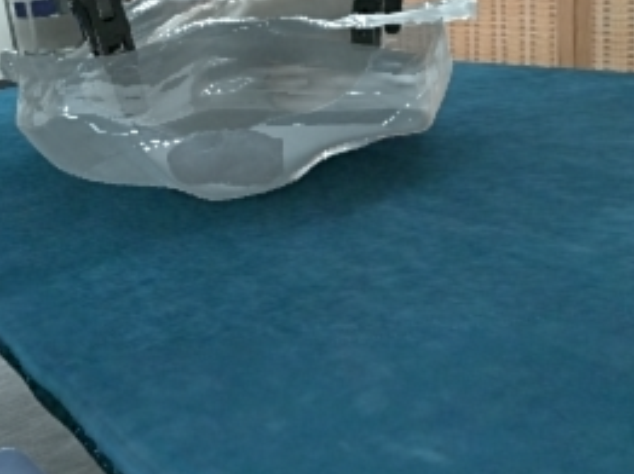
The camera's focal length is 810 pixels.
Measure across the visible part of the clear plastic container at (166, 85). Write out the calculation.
Physical size ~ 35.6 cm
Opposite edges: (2, 75), (439, 103)
Size in pixels = sqrt((439 - 2)**2 + (103 - 75)**2) = 438 px
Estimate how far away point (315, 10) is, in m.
0.611
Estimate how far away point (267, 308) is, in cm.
40.4
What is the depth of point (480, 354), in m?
0.337
